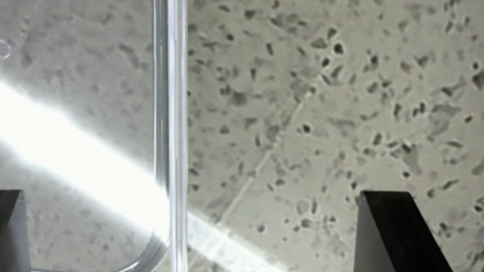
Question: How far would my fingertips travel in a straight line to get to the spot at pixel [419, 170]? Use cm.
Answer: Estimated at 11.1 cm.

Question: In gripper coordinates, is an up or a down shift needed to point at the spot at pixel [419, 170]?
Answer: To aim directly at the spot at pixel [419, 170], the end effector must shift, in its own frame, down.

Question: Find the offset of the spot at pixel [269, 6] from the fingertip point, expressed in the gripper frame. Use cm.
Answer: Go 2.1 cm to the right, 1.5 cm up and 9.4 cm forward.

